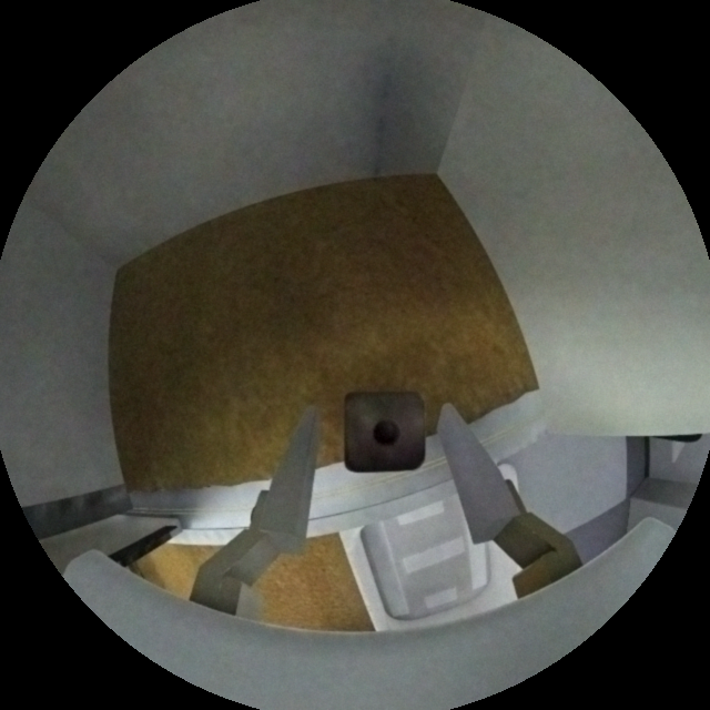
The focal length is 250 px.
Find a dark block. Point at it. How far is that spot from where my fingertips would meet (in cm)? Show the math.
Where the fingertips would meet: at (380, 418), depth: about 12.1 cm
Dark block: at (399, 424), depth: about 10.3 cm
Forward = object depth - fingertip depth = 10.3 - 12.1 = -1.8 cm
Right of the fingertips: about 0.6 cm
Down from the fingertips: about -0.2 cm
Total distance = sqrt(forward^2 + right^2 + down^2) = sqrt((-1.8)^2 + 0.6^2 + (-0.2)^2) = 1.9 cm
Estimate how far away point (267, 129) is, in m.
0.163
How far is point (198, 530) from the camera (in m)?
0.177
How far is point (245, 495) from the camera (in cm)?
19.1
